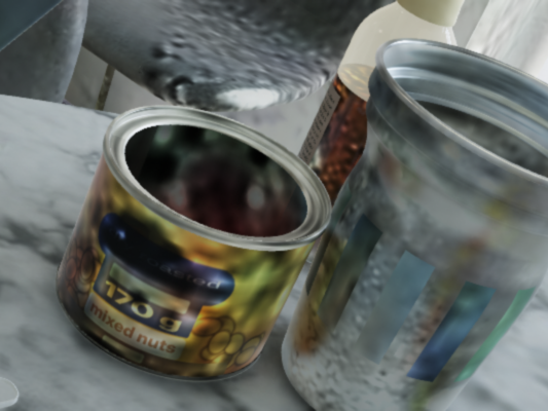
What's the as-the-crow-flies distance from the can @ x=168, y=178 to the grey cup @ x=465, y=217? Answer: approximately 13.7 cm
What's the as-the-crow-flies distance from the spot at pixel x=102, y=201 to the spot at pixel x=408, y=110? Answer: approximately 10.8 cm
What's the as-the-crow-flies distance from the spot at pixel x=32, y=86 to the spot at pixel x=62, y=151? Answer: approximately 34.2 cm
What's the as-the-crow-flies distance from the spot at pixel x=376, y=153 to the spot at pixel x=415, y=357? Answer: approximately 7.0 cm
